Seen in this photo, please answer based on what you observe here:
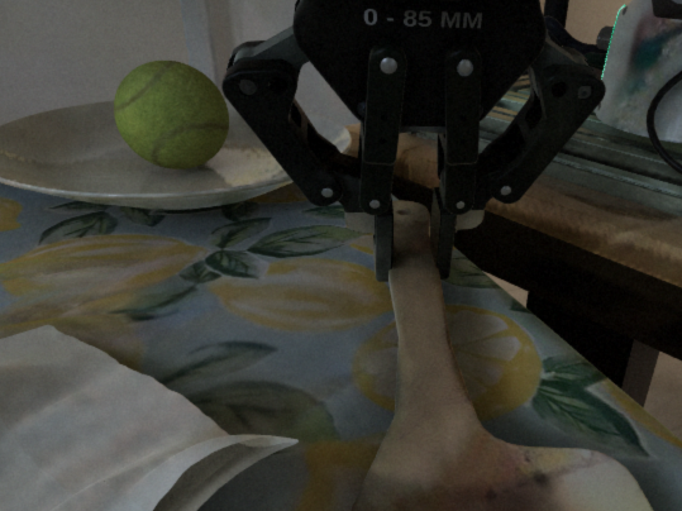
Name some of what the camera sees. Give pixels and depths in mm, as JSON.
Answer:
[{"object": "green ball", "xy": [147, 105], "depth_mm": 376}]

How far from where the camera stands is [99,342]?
0.251 m

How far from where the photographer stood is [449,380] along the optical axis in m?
0.190

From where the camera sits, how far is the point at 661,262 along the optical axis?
0.380 meters

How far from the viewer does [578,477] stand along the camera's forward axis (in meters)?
0.151

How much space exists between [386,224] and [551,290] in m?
0.275

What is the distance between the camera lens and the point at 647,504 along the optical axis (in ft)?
0.462

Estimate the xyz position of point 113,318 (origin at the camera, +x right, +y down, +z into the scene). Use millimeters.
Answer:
(-92, 27, 267)

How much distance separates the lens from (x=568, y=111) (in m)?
0.206

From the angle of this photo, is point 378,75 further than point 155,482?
Yes

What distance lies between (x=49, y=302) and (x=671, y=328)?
379 millimetres

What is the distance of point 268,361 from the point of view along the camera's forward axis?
0.771ft

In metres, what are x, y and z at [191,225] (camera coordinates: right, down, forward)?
(-0.079, -0.016, 0.352)

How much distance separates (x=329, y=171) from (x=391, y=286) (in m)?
0.055

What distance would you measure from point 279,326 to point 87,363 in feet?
0.232

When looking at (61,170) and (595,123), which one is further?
(595,123)

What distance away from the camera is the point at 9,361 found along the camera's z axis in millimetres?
226
